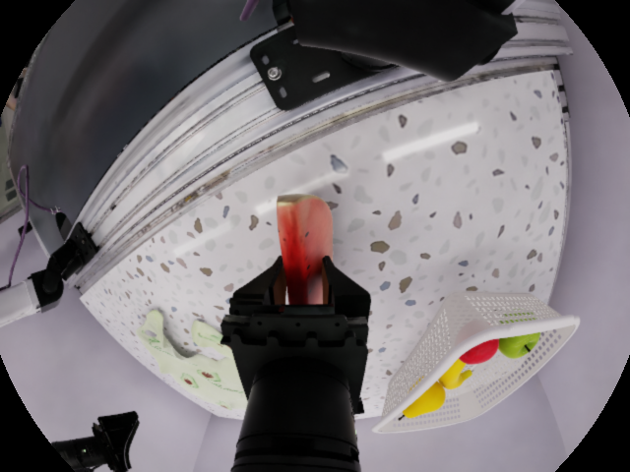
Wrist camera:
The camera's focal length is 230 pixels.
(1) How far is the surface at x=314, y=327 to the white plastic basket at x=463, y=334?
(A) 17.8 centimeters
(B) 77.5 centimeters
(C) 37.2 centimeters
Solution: (A) 17.8 centimeters
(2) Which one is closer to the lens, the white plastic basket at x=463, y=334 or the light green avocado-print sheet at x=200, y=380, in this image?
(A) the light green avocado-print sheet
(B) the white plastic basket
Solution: (B) the white plastic basket
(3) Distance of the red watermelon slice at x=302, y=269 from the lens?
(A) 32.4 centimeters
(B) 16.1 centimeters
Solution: (B) 16.1 centimeters
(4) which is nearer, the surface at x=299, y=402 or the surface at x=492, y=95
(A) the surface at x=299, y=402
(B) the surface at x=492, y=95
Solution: (A) the surface at x=299, y=402
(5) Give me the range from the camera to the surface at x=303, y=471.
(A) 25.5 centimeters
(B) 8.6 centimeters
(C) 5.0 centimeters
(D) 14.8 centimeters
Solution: (C) 5.0 centimeters
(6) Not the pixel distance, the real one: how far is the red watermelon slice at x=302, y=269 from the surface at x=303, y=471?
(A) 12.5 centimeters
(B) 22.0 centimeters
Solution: (A) 12.5 centimeters
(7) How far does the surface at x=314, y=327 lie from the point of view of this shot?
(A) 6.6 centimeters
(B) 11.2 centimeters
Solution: (B) 11.2 centimeters
